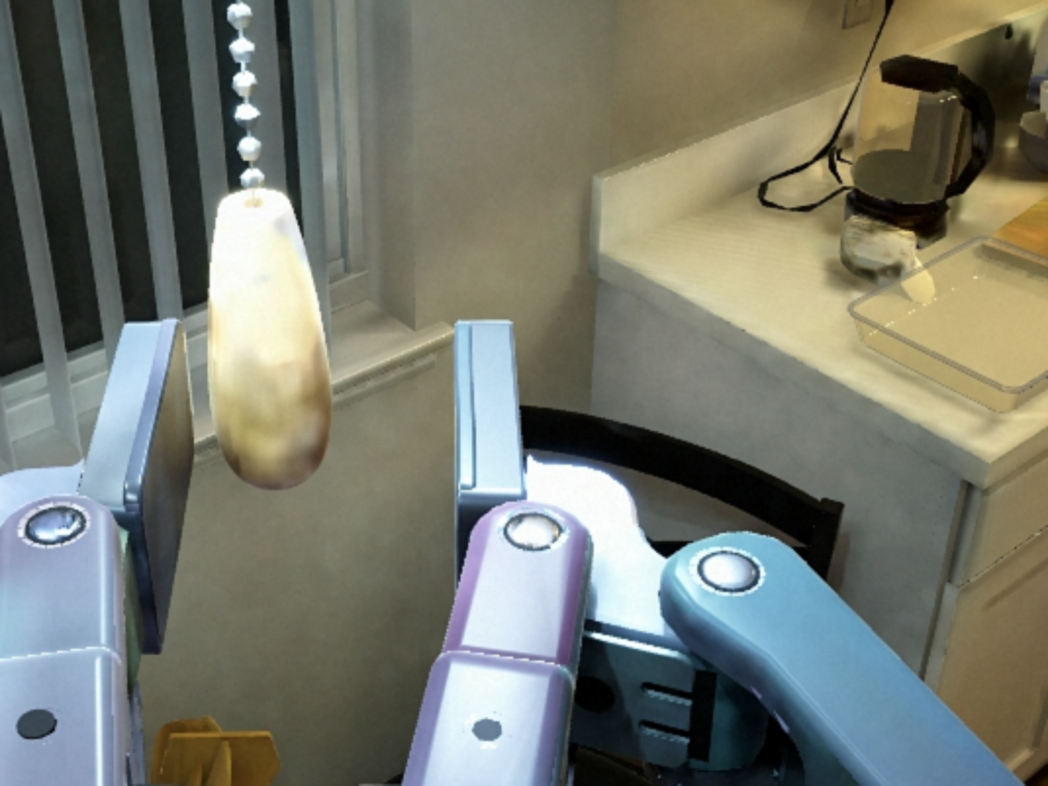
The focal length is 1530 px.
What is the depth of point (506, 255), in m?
2.046
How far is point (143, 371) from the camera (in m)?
0.177
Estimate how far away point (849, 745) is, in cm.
12.5
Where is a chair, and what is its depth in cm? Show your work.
Position in the image: (800, 524)
Opposite edges: (525, 405), (836, 543)
Apparent span = √((836 − 525)² + (543 − 405)²) = 340 px
Actual span ≈ 39.9 cm
Distance = focal length × actual span ÷ apparent span = 1530 × 39.9 ÷ 340 = 179.6 cm
